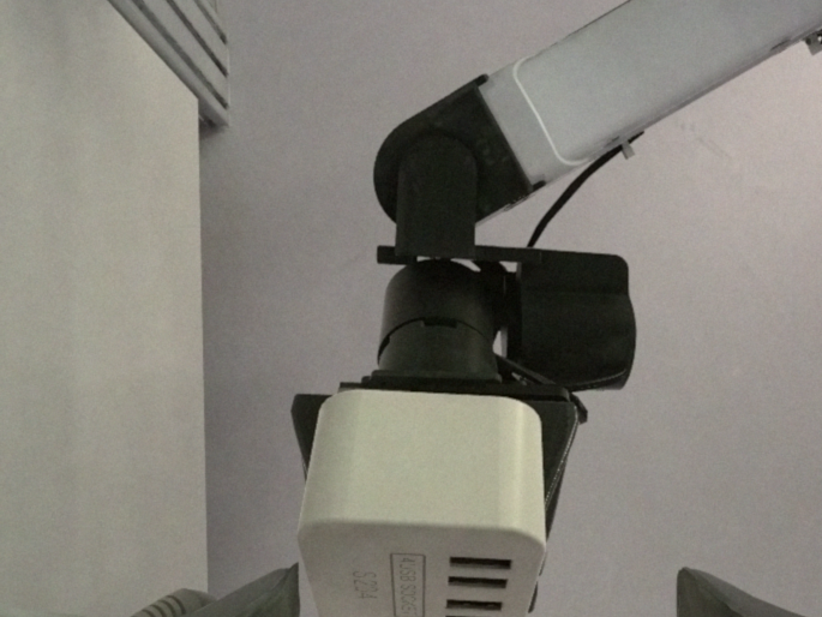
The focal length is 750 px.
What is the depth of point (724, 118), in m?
0.671
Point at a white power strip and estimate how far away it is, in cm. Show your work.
Location: (455, 569)
Edges: (302, 559), (539, 571)
Apparent size = √((539 - 302)² + (571 - 559)²) = 237 px
Actual size ≈ 4.8 cm
Distance = focal length · actual size / apparent size = 750 · 4.8 / 237 = 15.2 cm
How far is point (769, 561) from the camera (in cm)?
64.5
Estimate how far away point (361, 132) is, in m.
0.674
